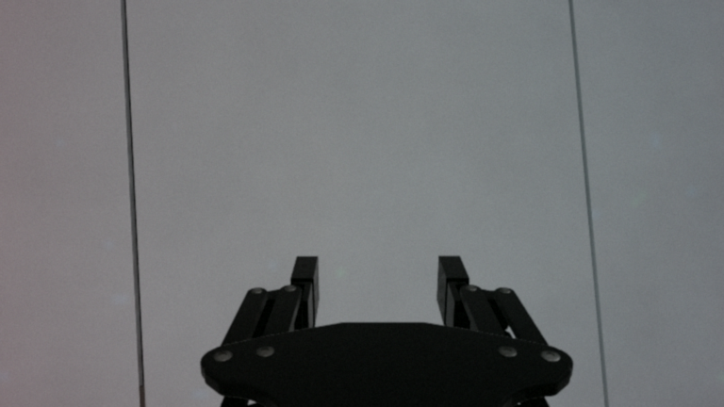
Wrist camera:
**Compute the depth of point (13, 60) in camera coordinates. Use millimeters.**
around 425 mm

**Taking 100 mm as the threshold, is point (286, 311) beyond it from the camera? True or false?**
true

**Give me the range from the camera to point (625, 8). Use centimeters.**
around 53.5 cm

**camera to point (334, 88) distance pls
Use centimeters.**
around 47.3 cm

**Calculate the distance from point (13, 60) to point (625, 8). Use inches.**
around 20.9 in

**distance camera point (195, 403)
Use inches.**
around 17.1 in

